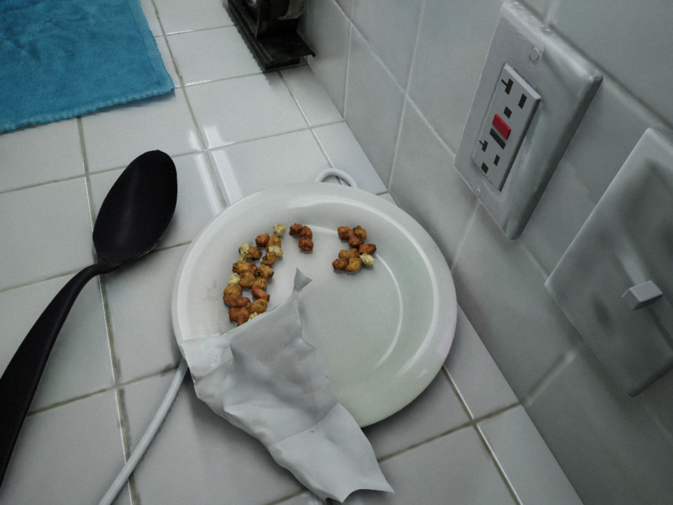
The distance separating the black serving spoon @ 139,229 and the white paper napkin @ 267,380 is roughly 19.9 cm.
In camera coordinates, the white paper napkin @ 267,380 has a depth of 31.2 cm.
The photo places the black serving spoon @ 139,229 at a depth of 43.3 cm.
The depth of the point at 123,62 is 58.0 cm.
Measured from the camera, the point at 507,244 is 32.4 cm away.
